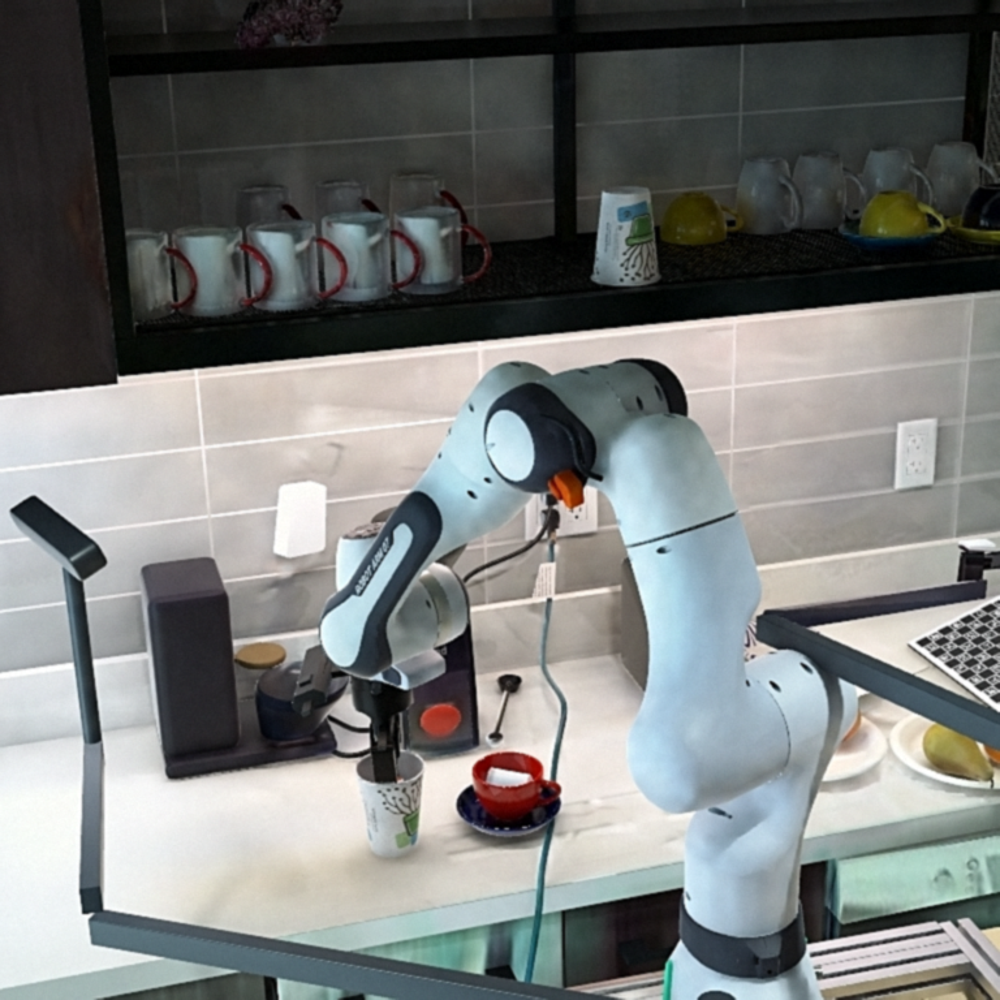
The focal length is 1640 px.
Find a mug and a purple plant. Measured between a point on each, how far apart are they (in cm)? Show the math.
Mug: pixel (297, 248), depth ~ 195.5 cm
Purple plant: pixel (309, 26), depth ~ 188.6 cm
Gap across the image ~ 24.5 cm
Depth gap = 195.5 - 188.6 = 6.9 cm
Straight-line distance = sqrt(gap across the image**2 + depth gap**2) = sqrt(24.5**2 + 6.9**2) = 25.5 cm
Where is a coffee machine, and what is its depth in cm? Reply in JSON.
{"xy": [190, 586], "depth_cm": 221.5}
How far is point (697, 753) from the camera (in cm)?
143.4
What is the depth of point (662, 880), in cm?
202.9
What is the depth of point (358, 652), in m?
1.791
